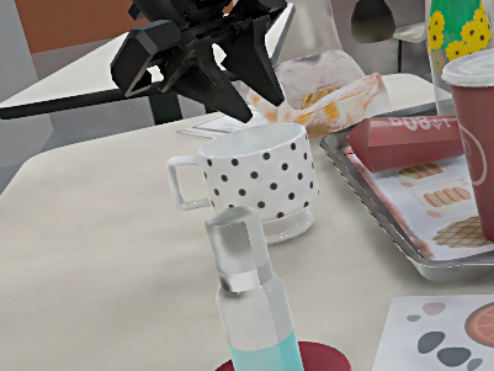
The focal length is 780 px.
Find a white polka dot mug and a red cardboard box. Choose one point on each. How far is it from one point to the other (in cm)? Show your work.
White polka dot mug: pixel (239, 174), depth ≈ 60.6 cm
Red cardboard box: pixel (373, 144), depth ≈ 69.9 cm
Gap across the image ≈ 11.7 cm
Depth gap = 69.9 − 60.6 = 9.3 cm
Total distance = √(gap across the image² + depth gap²) = √(11.7² + 9.3²) = 14.9 cm
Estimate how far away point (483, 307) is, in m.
0.475
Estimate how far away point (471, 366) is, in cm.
41.9
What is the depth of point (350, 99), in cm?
87.7
